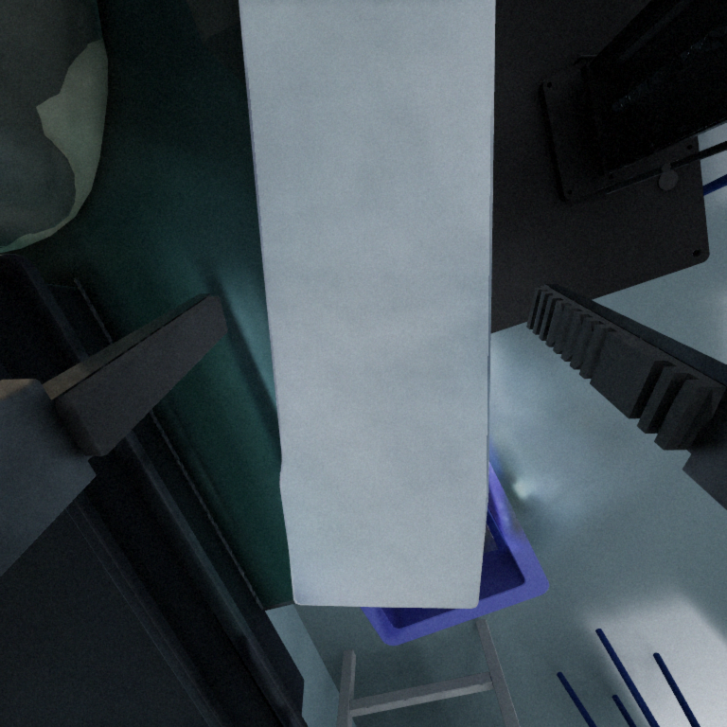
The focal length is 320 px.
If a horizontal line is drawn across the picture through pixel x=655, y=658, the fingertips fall above it.
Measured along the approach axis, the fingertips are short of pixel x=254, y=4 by 2.0 cm.
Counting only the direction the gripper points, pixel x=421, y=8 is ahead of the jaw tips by 1.9 cm.
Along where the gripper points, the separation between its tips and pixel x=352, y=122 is 1.3 cm.
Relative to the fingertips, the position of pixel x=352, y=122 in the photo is higher.
